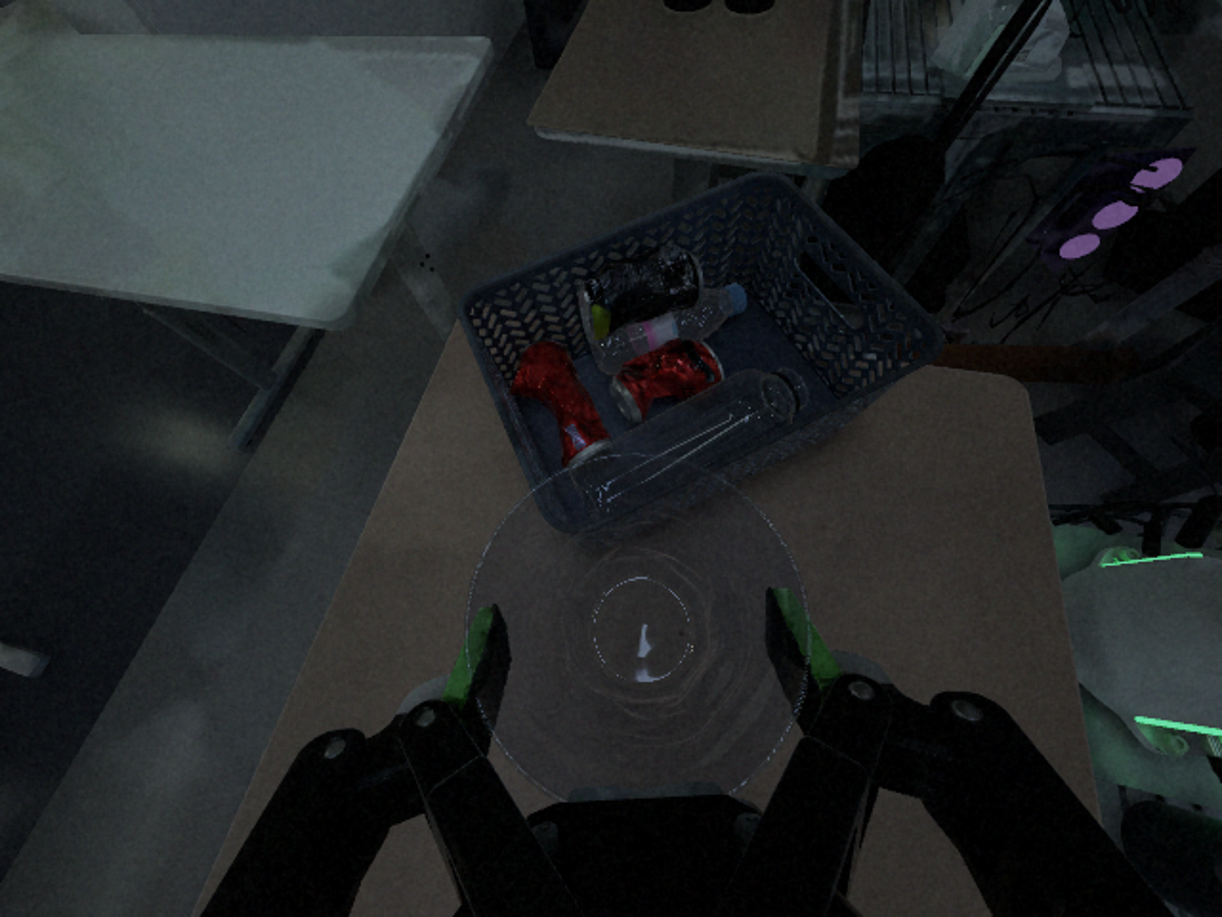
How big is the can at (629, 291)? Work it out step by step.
Physical size: about 11.3 cm
Edge pixels: (580, 309), (700, 267)
Size in pixels = sqrt((700 - 580)^2 + (309 - 267)^2) = 127 px
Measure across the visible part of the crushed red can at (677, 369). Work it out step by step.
Physical size: about 10.5 cm
Edge pixels: (614, 401), (714, 352)
Size in pixels = sqrt((714 - 614)^2 + (401 - 352)^2) = 111 px
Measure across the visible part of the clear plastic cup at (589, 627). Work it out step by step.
Physical size: about 9.7 cm
Edge pixels: (464, 631), (811, 620)
Size in pixels = sqrt((811 - 464)^2 + (631 - 620)^2) = 347 px
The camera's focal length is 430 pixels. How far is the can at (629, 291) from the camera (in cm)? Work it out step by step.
Distance = focal length * physical size / size in pixels = 430 * 11.3 / 127 = 38.3 cm
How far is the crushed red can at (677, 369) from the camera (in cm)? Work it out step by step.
Distance = focal length * physical size / size in pixels = 430 * 10.5 / 111 = 40.7 cm
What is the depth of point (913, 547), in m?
0.370
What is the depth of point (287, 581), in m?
1.273
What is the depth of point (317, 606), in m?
1.239
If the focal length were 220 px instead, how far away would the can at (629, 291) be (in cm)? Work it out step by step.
Distance = focal length * physical size / size in pixels = 220 * 11.3 / 127 = 19.6 cm
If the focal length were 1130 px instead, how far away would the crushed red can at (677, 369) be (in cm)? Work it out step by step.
Distance = focal length * physical size / size in pixels = 1130 * 10.5 / 111 = 106.9 cm
